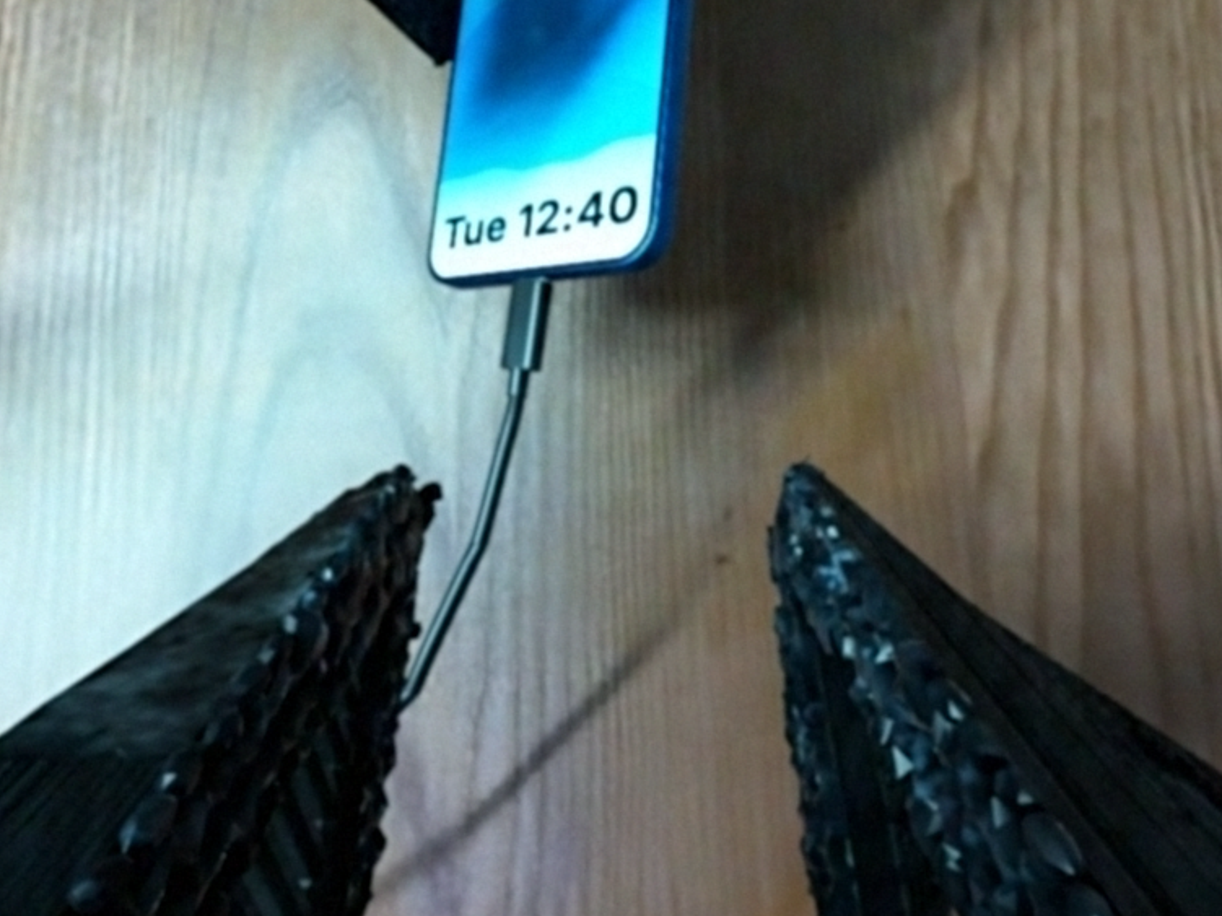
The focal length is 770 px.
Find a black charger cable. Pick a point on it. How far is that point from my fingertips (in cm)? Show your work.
Where the fingertips would meet: at (595, 505), depth ~ 10.1 cm
Black charger cable: at (461, 589), depth ~ 17.5 cm
Ahead = object depth - fingertip depth = 17.5 - 10.1 = 7.4 cm
Right of the fingertips ~ -3.1 cm
Down from the fingertips ~ 3.2 cm
Total distance = sqrt(ahead**2 + right**2 + down**2) = sqrt(7.4**2 + (-3.1)**2 + 3.2**2) = 8.6 cm
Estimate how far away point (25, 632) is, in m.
0.267
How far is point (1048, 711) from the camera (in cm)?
5.1
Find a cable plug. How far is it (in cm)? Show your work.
Pixel: (519, 324)
Edge pixels: (517, 393), (533, 278)
Size in pixels = sqrt((533 - 517)**2 + (393 - 278)**2) = 116 px
True size ~ 2.8 cm
Depth = focal length * true size / size in pixels = 770 * 2.8 / 116 = 18.6 cm
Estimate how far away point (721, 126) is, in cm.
28.2
